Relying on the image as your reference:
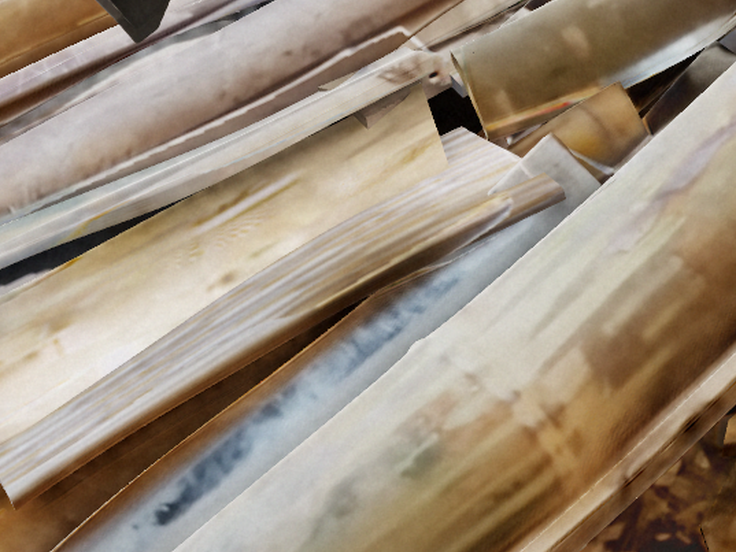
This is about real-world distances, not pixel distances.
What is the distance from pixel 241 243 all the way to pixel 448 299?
3.71 inches

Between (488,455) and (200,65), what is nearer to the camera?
(488,455)

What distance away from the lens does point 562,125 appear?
2144 millimetres

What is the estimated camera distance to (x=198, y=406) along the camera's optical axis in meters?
2.092

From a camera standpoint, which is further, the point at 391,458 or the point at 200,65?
the point at 200,65

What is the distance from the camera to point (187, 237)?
2110 millimetres

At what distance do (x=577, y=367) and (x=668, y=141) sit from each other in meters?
0.130

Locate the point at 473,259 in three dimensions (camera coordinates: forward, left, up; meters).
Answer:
(2.102, -0.046, 0.007)

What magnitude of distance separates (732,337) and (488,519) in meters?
0.148

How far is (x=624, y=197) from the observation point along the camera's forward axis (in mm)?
2081

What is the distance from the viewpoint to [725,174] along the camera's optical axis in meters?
2.085

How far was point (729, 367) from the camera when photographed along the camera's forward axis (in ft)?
6.782

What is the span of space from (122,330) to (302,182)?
105mm

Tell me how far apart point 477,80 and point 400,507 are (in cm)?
23.7

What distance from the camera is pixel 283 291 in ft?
6.853

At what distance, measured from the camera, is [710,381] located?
81.22 inches

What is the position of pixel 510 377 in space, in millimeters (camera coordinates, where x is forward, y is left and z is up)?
(2019, -60, -43)

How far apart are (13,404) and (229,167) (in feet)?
0.463

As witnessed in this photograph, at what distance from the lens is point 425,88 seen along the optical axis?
7.044 feet

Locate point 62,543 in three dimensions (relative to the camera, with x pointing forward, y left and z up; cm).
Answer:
(204.7, 13.0, -11.4)
